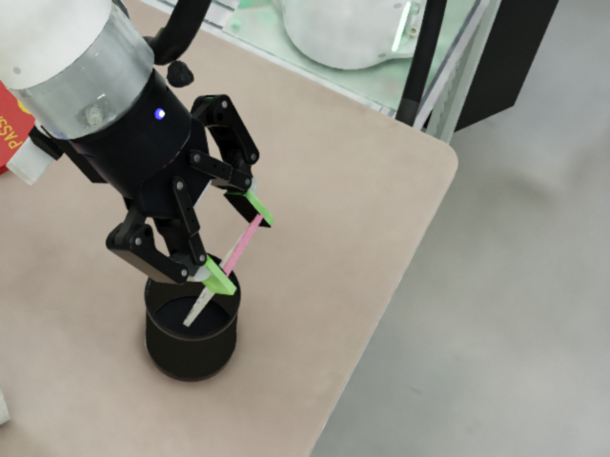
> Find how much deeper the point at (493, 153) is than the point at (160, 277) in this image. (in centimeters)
The point at (493, 153) is farther by 139cm.
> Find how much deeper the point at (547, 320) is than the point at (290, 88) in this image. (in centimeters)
The point at (547, 320) is farther by 86cm.
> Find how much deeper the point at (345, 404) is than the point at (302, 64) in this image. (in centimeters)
The point at (345, 404) is farther by 59cm.
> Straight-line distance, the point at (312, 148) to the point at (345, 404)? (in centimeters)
They're about 87cm apart.
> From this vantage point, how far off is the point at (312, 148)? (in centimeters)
125cm, roughly.
